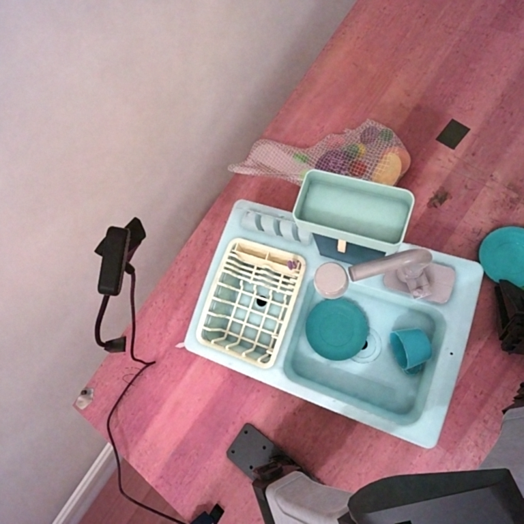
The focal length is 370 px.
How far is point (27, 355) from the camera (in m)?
0.714
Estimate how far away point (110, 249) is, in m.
0.437
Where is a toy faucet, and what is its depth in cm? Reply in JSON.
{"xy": [437, 279], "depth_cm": 52.3}
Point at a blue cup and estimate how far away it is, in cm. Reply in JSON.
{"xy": [415, 352], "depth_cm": 52.4}
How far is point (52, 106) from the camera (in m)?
0.492
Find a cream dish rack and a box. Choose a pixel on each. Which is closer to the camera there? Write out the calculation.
Cream dish rack: at (269, 258), depth ≈ 60.7 cm
Box: at (364, 225), depth ≈ 38.6 cm
Compare the depths: 38.6 < 60.7
Answer: box
